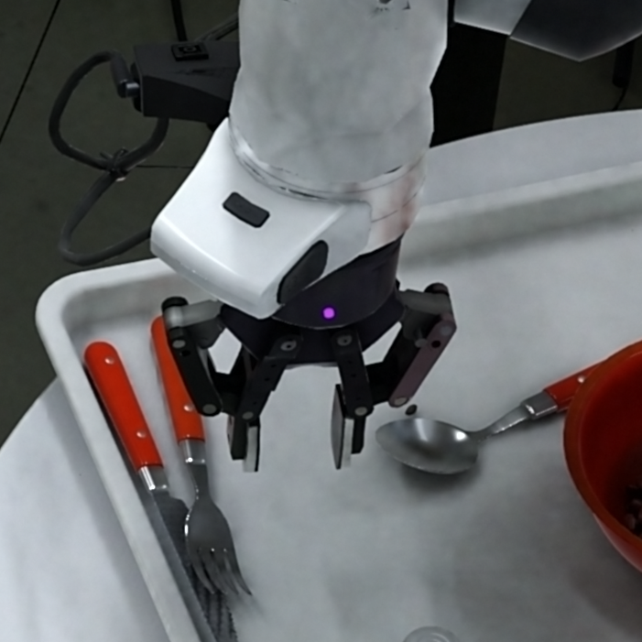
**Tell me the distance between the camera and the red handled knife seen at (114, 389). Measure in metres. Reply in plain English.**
The red handled knife seen at (114, 389) is at a depth of 2.15 metres.

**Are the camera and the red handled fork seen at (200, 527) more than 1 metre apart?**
yep

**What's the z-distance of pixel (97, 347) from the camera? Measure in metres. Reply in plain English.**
Pixel (97, 347) is at a depth of 2.17 metres.

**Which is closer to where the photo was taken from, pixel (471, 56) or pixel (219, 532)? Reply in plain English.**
Depth-wise, of pixel (471, 56) and pixel (219, 532), the nearer is pixel (219, 532).

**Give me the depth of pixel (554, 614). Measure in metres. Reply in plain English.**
The distance between the lens and pixel (554, 614) is 2.09 metres.

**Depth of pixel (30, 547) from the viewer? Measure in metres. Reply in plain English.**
Seen from the camera, pixel (30, 547) lies at a depth of 2.10 metres.

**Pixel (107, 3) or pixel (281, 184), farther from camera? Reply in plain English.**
Of pixel (107, 3) and pixel (281, 184), the camera is farther from pixel (107, 3).

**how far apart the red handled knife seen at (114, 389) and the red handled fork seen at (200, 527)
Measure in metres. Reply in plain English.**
As the crow flies, the red handled knife seen at (114, 389) to the red handled fork seen at (200, 527) is 0.09 metres.

